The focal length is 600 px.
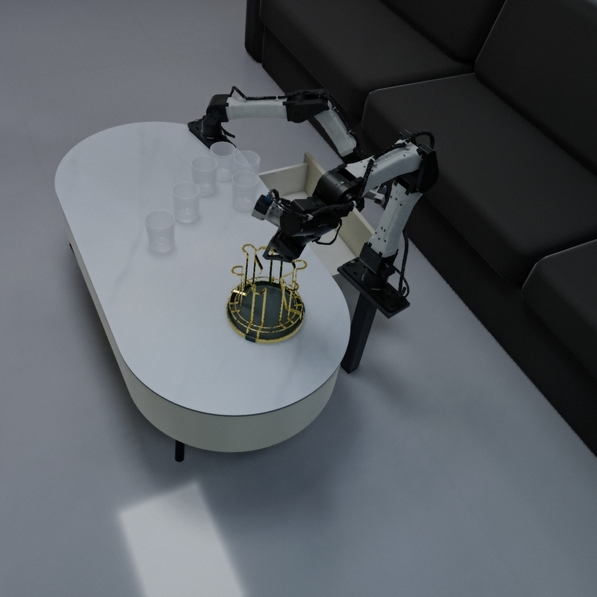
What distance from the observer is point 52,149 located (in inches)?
99.08

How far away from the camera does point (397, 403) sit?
1.874 metres

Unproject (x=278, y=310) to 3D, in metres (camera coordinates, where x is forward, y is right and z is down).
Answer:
(1.571, -0.053, 0.032)

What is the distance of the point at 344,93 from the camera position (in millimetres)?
2427

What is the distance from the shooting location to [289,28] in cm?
268.9

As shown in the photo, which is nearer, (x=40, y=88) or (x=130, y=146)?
(x=130, y=146)

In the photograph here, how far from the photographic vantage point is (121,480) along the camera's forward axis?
5.304ft

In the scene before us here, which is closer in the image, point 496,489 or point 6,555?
point 6,555

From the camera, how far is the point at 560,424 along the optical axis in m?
1.891

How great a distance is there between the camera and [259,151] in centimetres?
266.8

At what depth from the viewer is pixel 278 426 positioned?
1459mm

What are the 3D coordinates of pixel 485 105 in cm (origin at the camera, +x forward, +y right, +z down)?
(231.9, 71.6, -74.0)

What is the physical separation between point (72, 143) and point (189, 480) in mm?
1615

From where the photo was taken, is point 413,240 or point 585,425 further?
point 413,240

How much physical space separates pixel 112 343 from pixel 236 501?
53.5 cm

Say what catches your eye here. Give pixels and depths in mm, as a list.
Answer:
- clear cup [242, 186]: 1738 mm
- cup rack [278, 314]: 1563 mm

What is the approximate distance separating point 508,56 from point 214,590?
206.3 cm

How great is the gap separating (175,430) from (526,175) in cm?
141.6
